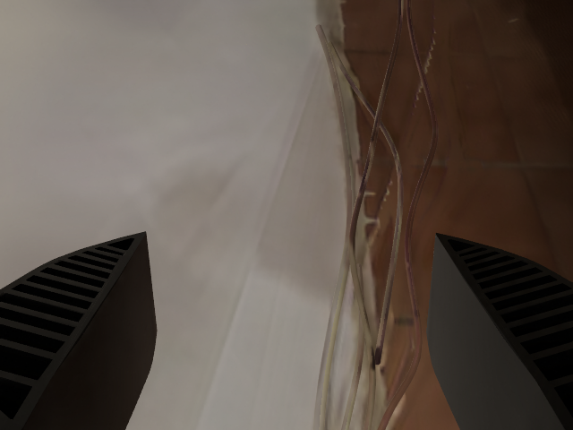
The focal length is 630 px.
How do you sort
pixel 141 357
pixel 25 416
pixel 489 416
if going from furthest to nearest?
pixel 141 357, pixel 489 416, pixel 25 416

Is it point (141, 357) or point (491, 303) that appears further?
point (141, 357)

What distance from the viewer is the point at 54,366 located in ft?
0.27

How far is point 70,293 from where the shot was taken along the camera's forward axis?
0.10 metres

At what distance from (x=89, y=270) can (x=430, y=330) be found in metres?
0.07

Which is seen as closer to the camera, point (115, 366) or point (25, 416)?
point (25, 416)

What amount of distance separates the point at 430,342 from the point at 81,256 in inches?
2.77

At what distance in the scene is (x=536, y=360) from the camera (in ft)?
0.28

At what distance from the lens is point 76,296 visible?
0.10 metres

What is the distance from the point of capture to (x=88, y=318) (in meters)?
0.09

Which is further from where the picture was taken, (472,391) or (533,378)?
(472,391)

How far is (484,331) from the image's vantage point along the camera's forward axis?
0.10 meters

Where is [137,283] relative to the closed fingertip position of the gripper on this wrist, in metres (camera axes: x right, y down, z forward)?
(-0.029, -0.001, -0.017)

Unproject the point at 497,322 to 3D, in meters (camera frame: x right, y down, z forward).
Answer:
(0.031, 0.016, 0.093)

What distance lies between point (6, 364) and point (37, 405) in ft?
0.05

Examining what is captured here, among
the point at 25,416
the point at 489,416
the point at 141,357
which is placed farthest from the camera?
the point at 141,357

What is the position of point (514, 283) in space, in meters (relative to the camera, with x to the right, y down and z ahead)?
(0.038, 0.011, 0.103)

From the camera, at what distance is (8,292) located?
3.96 inches

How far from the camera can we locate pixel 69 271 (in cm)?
10.7

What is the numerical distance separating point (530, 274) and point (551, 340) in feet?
0.07

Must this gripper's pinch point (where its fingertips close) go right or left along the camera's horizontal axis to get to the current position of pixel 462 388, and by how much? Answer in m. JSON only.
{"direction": "right", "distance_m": 0.029}

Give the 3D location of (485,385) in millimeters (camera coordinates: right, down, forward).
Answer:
(31, 26, 97)

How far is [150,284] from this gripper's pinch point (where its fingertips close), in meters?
0.03

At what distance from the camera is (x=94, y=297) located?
0.10 meters

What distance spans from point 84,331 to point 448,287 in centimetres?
6.3
